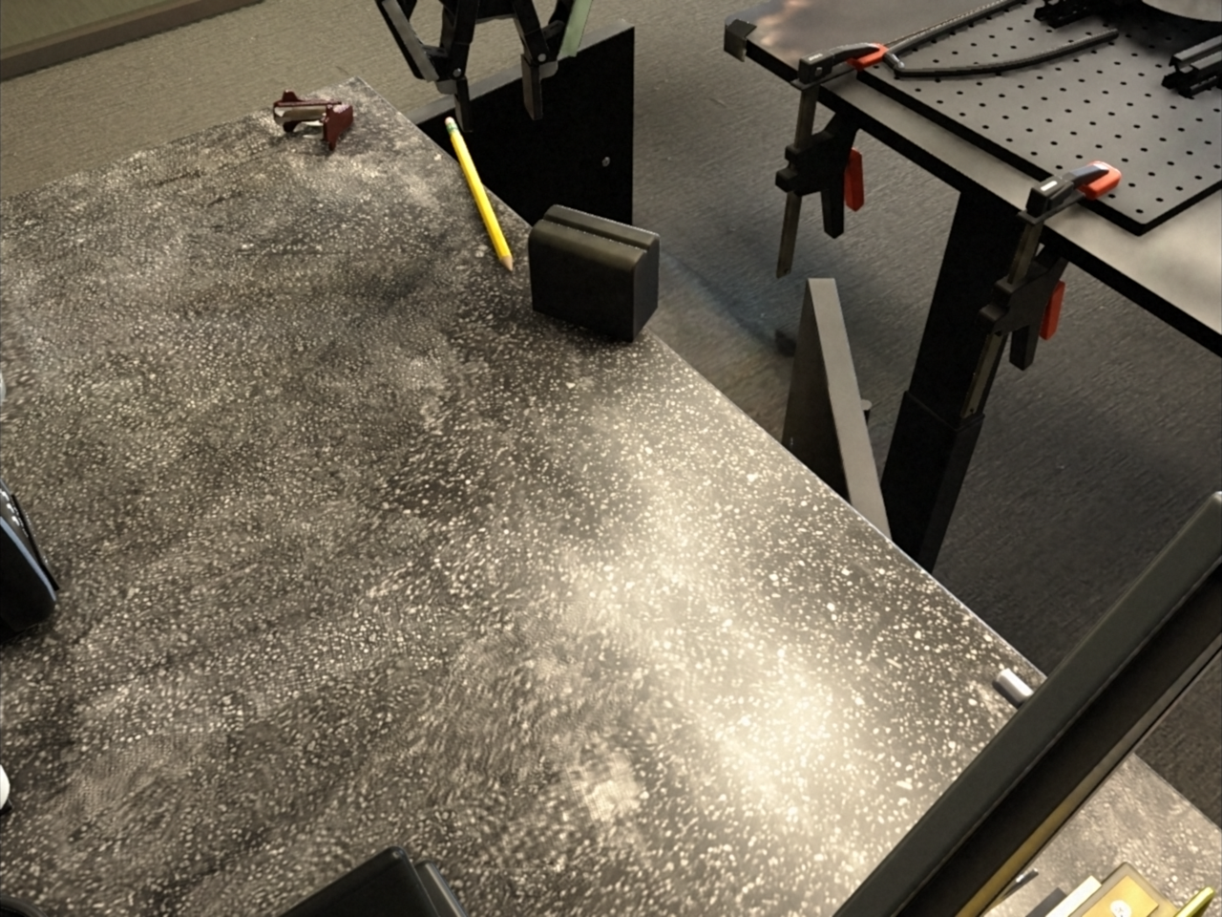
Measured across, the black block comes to 3.3 inches.
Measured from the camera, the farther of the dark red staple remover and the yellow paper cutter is the dark red staple remover.
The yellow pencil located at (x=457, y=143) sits 32.4 inches from the camera.
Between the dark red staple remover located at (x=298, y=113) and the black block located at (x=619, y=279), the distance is 13.2 inches.
